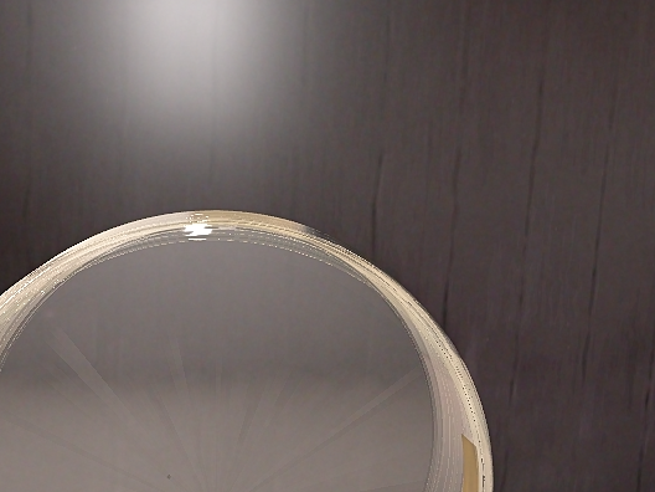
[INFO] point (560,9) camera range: 10.3 cm
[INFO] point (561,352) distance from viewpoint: 11.0 cm
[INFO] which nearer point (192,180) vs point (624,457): point (192,180)
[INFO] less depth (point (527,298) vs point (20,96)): point (20,96)
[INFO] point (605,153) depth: 10.7 cm
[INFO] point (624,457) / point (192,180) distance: 10.9 cm
